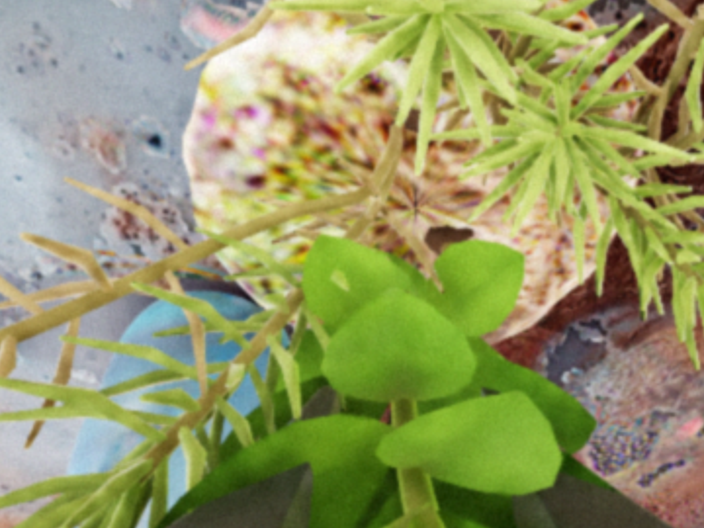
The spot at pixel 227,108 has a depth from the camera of 17.7 cm.
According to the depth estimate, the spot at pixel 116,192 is 29.3 cm from the camera.
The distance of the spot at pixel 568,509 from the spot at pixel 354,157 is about 13.0 cm.
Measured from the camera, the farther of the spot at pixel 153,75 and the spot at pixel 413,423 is the spot at pixel 153,75.
